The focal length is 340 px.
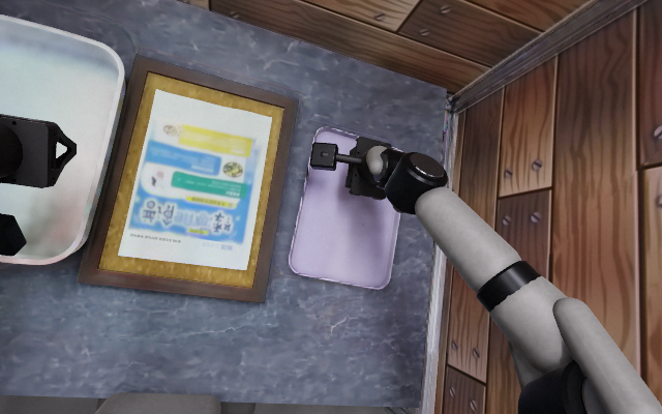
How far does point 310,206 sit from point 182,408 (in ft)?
1.278

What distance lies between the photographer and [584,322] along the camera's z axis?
0.937 ft

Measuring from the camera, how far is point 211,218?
61.8 centimetres

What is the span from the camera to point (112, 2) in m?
0.631

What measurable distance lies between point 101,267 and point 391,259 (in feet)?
1.713

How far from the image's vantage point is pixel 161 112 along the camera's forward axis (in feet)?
2.014

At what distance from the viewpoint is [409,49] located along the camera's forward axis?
2.348 ft

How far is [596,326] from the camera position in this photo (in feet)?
0.926

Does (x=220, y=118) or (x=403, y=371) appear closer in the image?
(x=220, y=118)

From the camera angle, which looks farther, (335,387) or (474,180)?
(474,180)

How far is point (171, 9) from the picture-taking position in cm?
66.0

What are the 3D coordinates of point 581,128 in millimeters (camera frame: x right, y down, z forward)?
(397, -124, 545)

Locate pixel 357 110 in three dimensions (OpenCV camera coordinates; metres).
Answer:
(0.058, -0.211, 0.751)

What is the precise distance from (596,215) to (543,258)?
0.106 metres

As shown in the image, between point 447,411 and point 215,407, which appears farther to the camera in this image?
point 447,411

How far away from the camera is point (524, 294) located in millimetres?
322

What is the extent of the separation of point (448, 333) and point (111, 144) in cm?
76.1

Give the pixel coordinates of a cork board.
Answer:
(223, 91)
